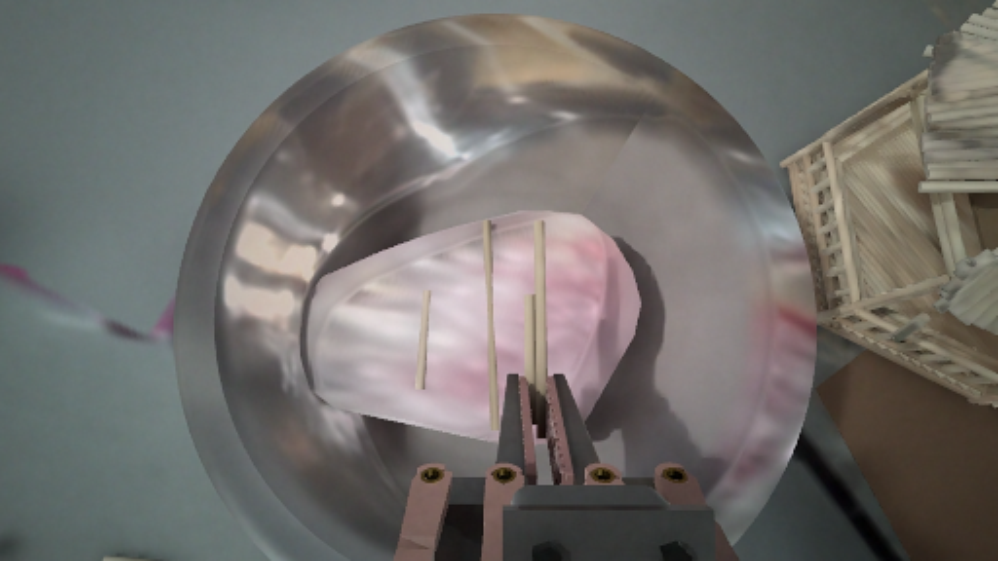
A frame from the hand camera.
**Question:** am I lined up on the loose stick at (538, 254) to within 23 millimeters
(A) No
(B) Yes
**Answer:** (A) No

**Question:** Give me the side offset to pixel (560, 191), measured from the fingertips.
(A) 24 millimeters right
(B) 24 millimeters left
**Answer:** (A) 24 millimeters right

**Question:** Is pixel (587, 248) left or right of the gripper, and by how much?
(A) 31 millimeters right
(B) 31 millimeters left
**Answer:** (A) 31 millimeters right

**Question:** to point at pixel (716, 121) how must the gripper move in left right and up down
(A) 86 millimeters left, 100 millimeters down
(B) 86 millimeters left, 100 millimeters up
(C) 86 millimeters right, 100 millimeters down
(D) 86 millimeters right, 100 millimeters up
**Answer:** (D) 86 millimeters right, 100 millimeters up

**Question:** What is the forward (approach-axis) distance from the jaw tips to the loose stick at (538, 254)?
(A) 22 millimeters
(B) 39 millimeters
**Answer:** (A) 22 millimeters

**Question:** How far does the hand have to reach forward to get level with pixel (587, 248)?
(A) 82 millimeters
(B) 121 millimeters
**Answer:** (A) 82 millimeters

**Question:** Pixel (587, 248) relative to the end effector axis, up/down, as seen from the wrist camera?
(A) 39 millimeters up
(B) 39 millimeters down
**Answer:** (A) 39 millimeters up

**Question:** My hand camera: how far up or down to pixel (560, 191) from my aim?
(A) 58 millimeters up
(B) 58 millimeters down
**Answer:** (A) 58 millimeters up

